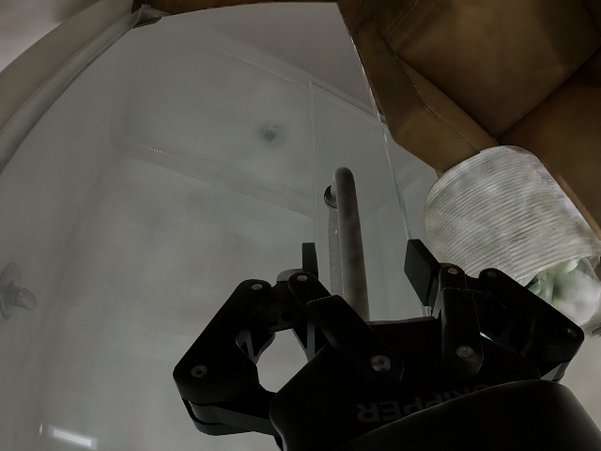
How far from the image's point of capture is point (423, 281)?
13.7cm

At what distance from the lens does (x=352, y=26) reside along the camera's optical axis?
0.974 metres

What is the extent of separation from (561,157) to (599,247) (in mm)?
489

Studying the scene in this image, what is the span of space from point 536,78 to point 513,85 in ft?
0.290

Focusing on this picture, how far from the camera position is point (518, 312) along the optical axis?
3.70 inches

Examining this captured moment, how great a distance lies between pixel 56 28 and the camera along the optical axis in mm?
415

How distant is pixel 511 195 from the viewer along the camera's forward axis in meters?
0.472

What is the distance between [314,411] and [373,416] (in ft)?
0.048

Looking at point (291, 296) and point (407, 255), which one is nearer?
point (291, 296)

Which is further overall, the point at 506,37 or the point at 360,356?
the point at 506,37

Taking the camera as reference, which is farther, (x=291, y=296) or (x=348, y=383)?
(x=291, y=296)

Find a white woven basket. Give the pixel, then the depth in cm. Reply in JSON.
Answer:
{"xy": [466, 217], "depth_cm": 53.2}

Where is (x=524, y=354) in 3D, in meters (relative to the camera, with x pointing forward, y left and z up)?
(0.080, -0.081, -0.046)

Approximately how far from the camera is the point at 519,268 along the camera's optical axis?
387mm

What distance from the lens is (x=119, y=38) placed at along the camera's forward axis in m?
0.777

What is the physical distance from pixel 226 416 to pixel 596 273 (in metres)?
0.708

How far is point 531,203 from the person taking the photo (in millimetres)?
435

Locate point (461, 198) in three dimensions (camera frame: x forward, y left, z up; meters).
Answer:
(0.559, -0.334, 0.055)
